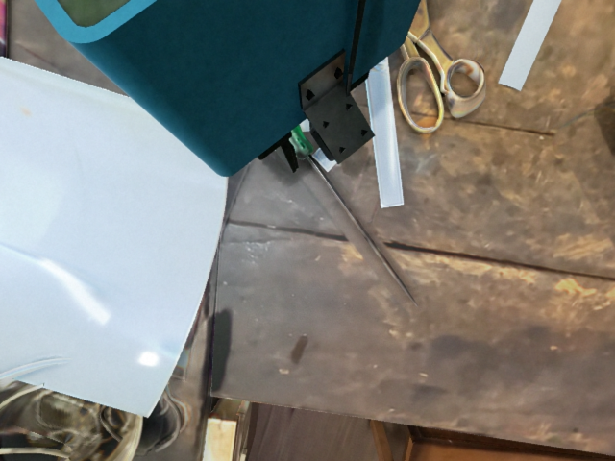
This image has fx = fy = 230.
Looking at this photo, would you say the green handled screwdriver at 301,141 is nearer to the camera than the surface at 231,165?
No
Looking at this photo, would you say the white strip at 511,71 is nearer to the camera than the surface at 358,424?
Yes
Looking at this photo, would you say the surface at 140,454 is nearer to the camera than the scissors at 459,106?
No
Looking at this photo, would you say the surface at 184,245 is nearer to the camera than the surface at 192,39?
No
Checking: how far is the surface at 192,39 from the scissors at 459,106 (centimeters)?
Roughly 24.3 centimeters
